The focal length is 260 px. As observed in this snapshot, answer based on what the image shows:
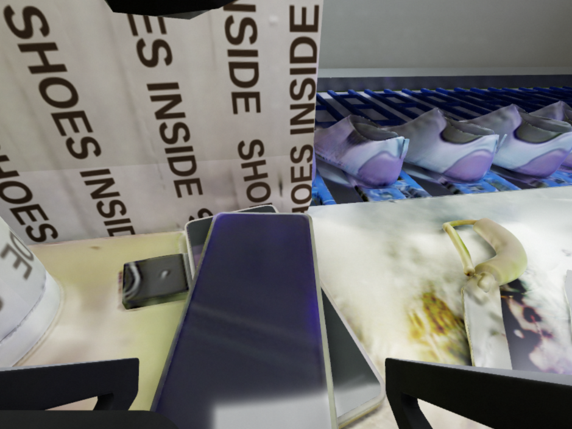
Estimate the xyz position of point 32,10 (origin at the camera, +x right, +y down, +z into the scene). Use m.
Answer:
(-0.148, -0.119, 0.156)

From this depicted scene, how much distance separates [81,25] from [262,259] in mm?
182

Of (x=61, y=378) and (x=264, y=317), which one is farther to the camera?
(x=264, y=317)

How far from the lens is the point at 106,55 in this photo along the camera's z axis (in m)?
0.172

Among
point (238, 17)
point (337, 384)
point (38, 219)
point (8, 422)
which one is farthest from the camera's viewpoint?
point (38, 219)

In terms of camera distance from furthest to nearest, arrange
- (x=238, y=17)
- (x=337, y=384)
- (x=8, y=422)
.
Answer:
1. (x=238, y=17)
2. (x=337, y=384)
3. (x=8, y=422)

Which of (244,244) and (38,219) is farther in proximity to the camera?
(38,219)

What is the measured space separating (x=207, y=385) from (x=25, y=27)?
22.7cm

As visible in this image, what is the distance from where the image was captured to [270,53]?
18.6 cm

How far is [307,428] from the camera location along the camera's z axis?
4.07 inches

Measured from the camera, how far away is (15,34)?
0.525 feet

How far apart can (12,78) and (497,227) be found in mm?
361

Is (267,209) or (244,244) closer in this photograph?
(244,244)

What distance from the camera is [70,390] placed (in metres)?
0.073

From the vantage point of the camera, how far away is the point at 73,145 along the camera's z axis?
19.2 cm

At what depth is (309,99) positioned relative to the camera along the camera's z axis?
20.8cm

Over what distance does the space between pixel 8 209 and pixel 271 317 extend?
22.4cm

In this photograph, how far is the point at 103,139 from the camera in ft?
0.635

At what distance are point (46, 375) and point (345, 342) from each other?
0.123m

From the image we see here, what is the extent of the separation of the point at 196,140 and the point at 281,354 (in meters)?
0.164

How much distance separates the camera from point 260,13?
0.570 feet

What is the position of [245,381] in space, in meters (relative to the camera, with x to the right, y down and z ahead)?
(-0.018, 0.076, 0.116)

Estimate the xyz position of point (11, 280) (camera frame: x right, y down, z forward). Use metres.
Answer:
(-0.146, 0.035, 0.140)
